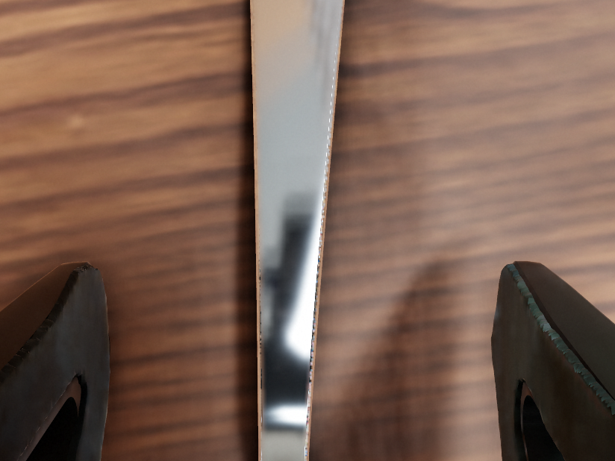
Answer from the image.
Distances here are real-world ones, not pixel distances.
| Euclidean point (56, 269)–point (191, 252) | 0.030m |
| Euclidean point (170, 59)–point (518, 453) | 0.070m |
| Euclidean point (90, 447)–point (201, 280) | 0.034m |
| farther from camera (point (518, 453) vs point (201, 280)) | point (201, 280) |
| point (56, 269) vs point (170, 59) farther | point (170, 59) |
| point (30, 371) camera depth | 0.073m |
